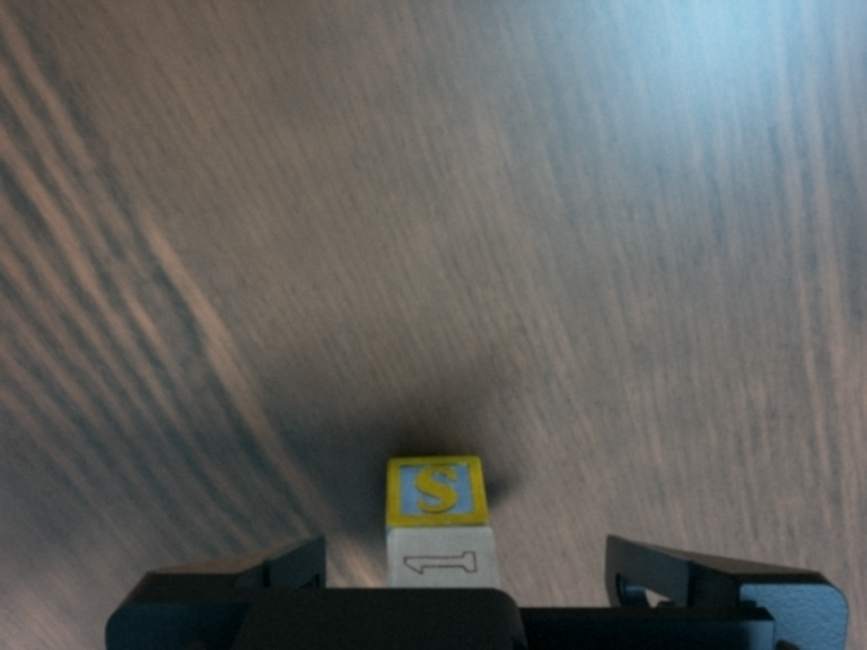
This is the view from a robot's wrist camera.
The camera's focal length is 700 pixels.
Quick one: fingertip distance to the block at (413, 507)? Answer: Approx. 22 millimeters.
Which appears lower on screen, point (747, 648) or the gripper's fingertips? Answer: Point (747, 648).
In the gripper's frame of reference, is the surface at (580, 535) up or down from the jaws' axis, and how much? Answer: Down: 17 millimeters.
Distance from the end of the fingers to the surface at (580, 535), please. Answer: Approx. 69 millimeters.
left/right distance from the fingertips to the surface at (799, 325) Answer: Right: 102 millimeters.
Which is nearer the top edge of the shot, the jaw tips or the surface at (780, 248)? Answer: The surface at (780, 248).
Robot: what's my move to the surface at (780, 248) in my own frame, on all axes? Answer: Right: 90 millimeters / up: 89 millimeters / forward: 12 millimeters.
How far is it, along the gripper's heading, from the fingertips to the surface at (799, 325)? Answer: Approx. 22 millimeters.
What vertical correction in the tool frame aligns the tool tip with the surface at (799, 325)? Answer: Up: 65 millimeters.
